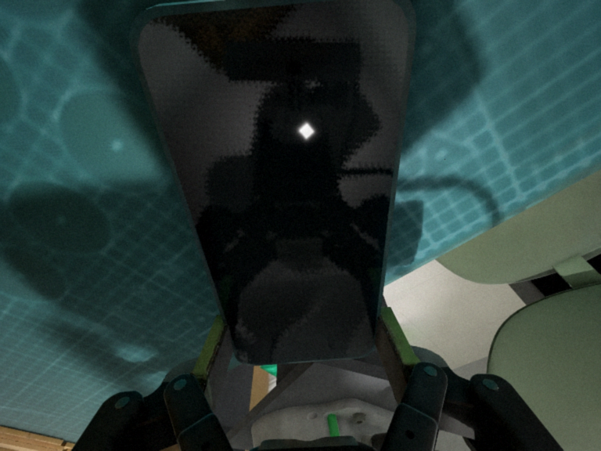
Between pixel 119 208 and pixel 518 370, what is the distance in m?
0.690

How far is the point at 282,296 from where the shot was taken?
12.5cm

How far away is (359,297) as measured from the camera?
0.127m

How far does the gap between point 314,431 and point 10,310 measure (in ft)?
0.892

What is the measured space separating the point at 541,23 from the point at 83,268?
25.4 centimetres

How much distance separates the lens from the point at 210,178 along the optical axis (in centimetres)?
9.3

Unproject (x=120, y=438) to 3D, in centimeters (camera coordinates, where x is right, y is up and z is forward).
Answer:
(-5.8, -6.9, 8.5)

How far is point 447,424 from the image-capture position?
9.7 cm

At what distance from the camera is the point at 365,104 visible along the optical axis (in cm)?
8.2

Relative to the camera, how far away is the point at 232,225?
10.4 cm

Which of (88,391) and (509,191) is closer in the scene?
(509,191)

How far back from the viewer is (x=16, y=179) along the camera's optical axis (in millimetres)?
127

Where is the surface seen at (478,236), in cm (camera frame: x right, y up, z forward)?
(33.0, -2.1, 48.7)

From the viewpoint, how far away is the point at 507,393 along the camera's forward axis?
89 mm

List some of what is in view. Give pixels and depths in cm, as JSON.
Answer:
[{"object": "black phone", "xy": [307, 109], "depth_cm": 8.3}]

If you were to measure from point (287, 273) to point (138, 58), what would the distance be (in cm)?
9.1

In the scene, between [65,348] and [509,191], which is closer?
[509,191]

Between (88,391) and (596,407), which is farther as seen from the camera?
(596,407)
